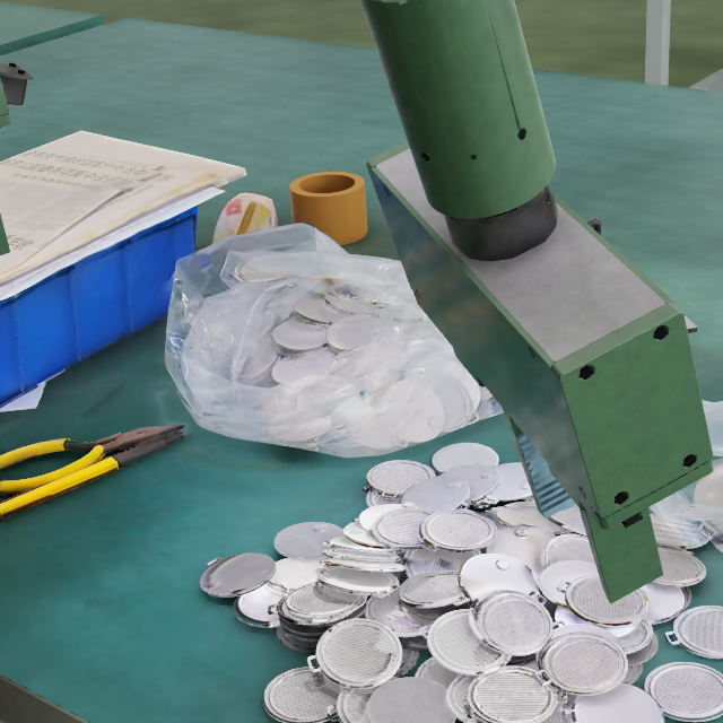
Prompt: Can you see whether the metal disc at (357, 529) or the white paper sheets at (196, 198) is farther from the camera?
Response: The white paper sheets is more distant.

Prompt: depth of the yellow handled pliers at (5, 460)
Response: Estimated at 89.9cm.

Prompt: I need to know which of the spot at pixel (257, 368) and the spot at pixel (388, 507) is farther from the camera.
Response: That would be the spot at pixel (257, 368).

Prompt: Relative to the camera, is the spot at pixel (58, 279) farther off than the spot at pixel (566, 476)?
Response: yep

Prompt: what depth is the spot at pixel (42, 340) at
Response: That's 99.6cm.

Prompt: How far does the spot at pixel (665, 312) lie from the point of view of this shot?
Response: Approximately 42.3cm.

